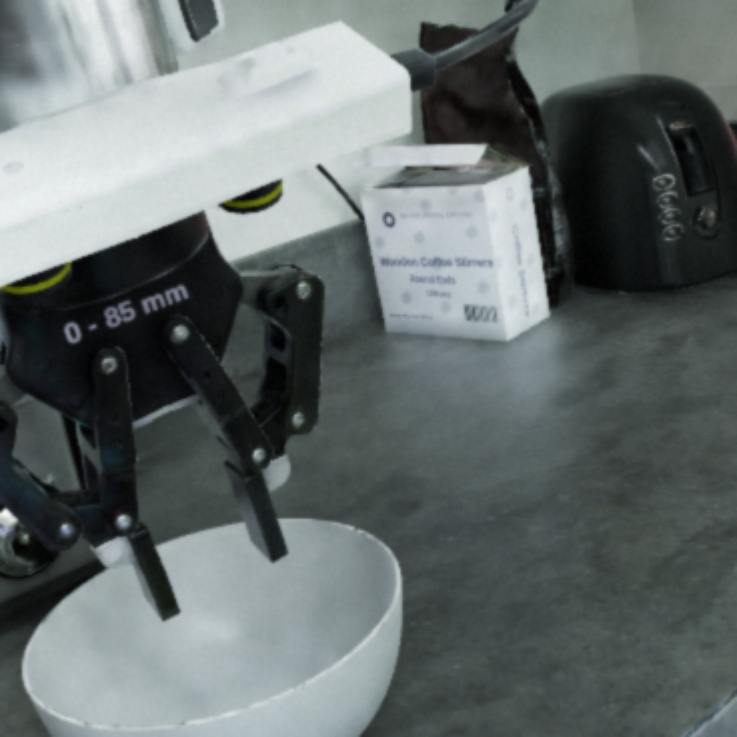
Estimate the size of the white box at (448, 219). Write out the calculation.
True span ~ 17.6 cm
Edge pixels: (438, 144), (464, 338)
Span in pixels = sqrt((464 - 438)**2 + (338 - 144)**2) = 196 px
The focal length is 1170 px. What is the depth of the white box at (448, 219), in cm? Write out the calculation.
Depth = focal length * true span / span in pixels = 1170 * 17.6 / 196 = 105.1 cm
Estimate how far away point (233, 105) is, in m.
0.30
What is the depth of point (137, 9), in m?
0.34
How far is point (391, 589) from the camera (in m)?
0.55
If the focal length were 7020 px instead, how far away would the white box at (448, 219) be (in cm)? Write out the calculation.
Depth = focal length * true span / span in pixels = 7020 * 17.6 / 196 = 630.4 cm
